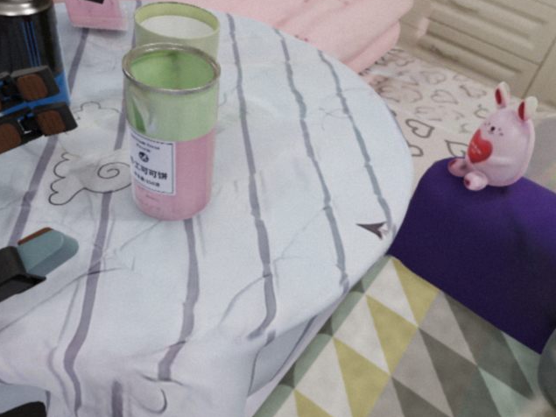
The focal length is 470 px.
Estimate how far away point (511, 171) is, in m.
0.752
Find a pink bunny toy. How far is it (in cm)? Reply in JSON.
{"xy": [494, 147], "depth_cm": 74.5}
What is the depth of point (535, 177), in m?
1.283
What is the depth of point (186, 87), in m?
0.396
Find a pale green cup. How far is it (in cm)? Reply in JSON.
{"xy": [204, 43], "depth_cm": 44.6}
